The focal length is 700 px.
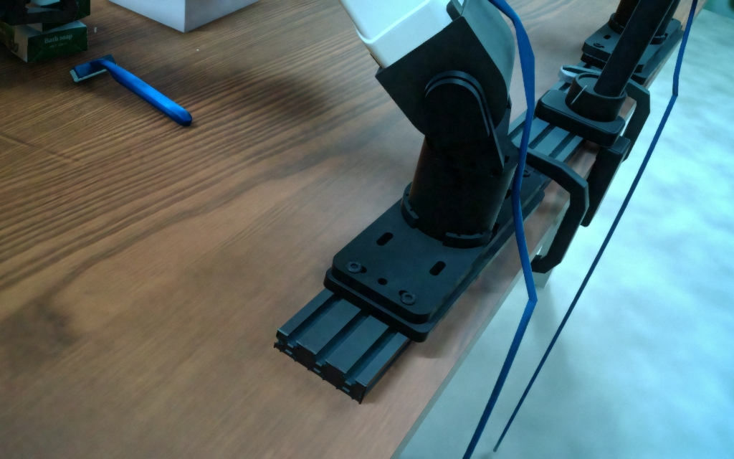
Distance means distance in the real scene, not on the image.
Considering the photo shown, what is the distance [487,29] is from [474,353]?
3.711ft

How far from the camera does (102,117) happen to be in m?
0.563

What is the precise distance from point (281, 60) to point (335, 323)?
362mm

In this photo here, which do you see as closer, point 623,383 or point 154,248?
point 154,248

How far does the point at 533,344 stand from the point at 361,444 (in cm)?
119.4

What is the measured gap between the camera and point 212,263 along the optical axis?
1.504 ft

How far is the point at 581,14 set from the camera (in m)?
0.956

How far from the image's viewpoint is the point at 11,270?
1.387 ft

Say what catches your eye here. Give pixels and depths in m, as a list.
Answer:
- blue razor (147, 91): 0.575 m

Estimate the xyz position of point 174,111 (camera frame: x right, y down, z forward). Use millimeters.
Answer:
(-155, -95, 567)

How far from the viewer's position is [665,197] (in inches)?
81.63

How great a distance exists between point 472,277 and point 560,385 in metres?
1.065

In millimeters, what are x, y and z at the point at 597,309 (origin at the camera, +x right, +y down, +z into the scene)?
(534, 185, 1632)

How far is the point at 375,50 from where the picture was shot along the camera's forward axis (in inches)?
15.60

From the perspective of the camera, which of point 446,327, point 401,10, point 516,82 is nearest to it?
point 401,10

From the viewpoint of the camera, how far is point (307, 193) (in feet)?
1.754

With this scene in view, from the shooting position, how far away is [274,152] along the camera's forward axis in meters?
0.569

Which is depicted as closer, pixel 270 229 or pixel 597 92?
pixel 270 229
